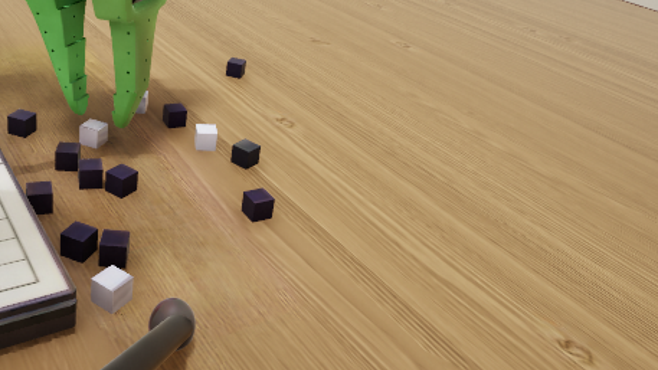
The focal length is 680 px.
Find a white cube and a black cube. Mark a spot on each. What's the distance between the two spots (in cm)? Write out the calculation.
White cube: pixel (113, 288), depth ≈ 24.5 cm
Black cube: pixel (120, 179), depth ≈ 31.4 cm
Gap in the image plane ≈ 3.2 cm
Depth gap = 31.4 - 24.5 = 6.9 cm
Distance = √(gap in the image plane² + depth gap²) = √(3.2² + 6.9²) = 7.6 cm
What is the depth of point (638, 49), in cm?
64.9
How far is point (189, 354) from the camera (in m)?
0.234
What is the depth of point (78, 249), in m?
0.270
